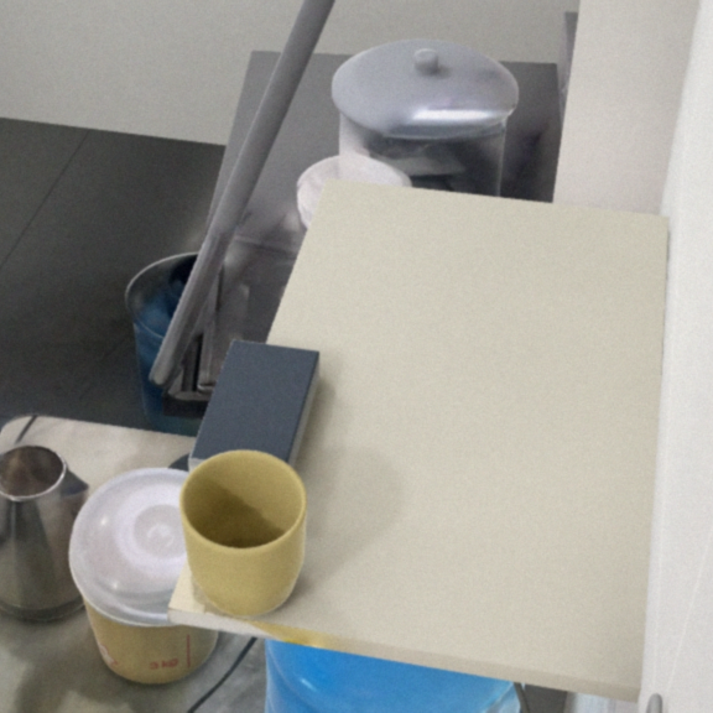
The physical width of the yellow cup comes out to 8 cm.
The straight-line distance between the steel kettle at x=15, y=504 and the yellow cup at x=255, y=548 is 88 cm.
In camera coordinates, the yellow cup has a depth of 86 cm.
